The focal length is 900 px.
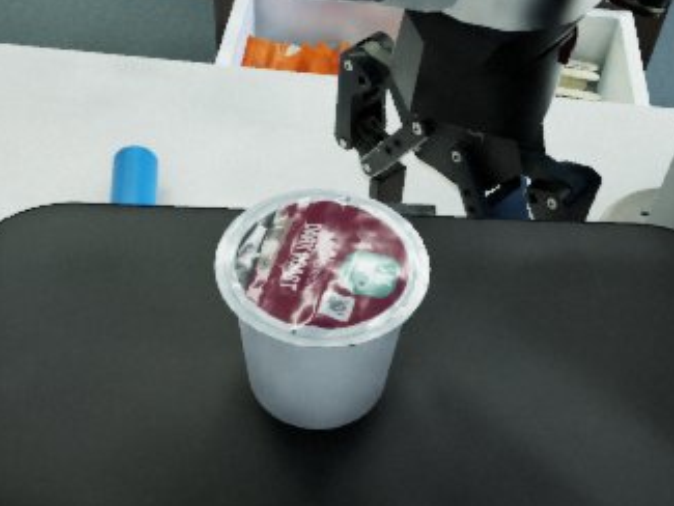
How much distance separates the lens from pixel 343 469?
0.224 m

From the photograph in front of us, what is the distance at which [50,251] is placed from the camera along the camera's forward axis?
27.1cm

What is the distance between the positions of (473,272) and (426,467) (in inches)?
2.76

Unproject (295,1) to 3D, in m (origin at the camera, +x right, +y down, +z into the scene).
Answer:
(-0.041, -0.245, 0.905)

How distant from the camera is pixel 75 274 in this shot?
0.265 m

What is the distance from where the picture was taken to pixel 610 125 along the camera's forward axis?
0.672 meters

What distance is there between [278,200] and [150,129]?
442 mm

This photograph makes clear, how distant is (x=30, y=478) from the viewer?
218mm

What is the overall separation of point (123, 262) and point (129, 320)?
2.3cm

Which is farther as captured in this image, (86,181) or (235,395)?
(86,181)

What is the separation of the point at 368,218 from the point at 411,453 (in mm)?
61

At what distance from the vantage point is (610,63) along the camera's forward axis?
0.897m

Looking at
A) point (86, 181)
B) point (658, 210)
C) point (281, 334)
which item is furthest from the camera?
point (86, 181)

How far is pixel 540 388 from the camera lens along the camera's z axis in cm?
24.4

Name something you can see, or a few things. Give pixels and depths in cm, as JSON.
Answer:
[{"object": "small cup", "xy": [322, 262], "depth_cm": 21.1}]

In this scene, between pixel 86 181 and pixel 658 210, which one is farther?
pixel 86 181

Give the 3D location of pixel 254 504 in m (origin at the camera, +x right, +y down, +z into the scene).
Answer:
(-0.020, 0.062, 0.216)

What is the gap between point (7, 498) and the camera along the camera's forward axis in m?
0.214
